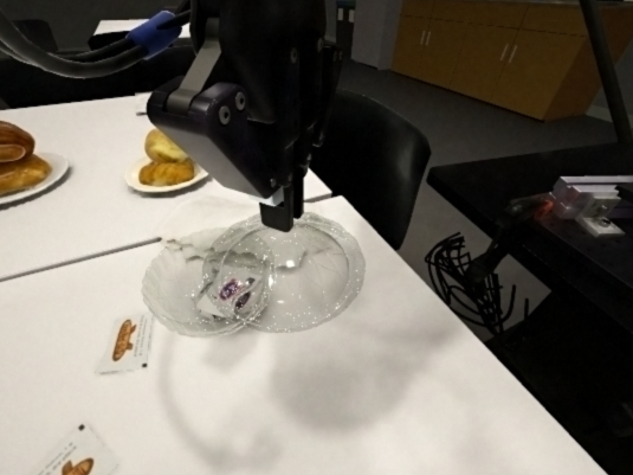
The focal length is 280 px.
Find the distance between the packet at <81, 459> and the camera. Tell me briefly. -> The packet at <81, 459> sits about 203 millimetres away.
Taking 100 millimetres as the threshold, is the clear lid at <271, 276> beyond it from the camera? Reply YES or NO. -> YES
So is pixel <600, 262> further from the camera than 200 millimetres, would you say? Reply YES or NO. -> YES
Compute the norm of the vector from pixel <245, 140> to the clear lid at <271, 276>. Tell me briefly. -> Best guess: 103 millimetres.
